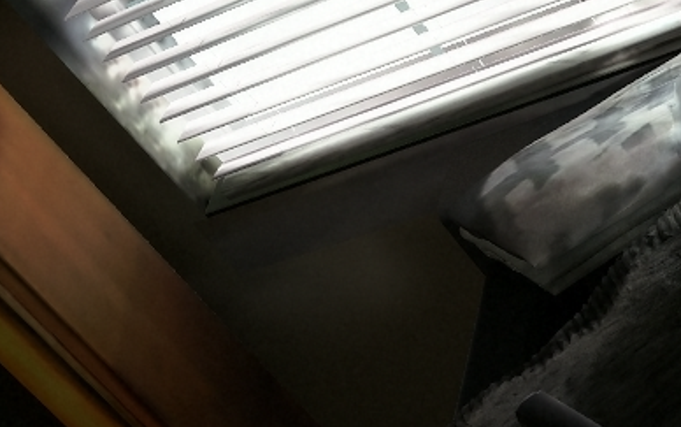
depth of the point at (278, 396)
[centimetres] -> About 295 cm from the camera.
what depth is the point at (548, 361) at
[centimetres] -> That's 217 cm.
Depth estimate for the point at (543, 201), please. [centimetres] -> Close to 231 cm.
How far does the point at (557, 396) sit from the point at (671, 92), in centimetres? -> The distance is about 41 cm.
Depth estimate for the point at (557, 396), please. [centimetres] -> I'd say 215 cm.
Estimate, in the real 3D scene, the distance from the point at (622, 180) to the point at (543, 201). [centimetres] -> Best guess: 11 cm.
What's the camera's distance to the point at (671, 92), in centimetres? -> Estimated at 231 cm.
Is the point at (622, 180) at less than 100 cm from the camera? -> Nope
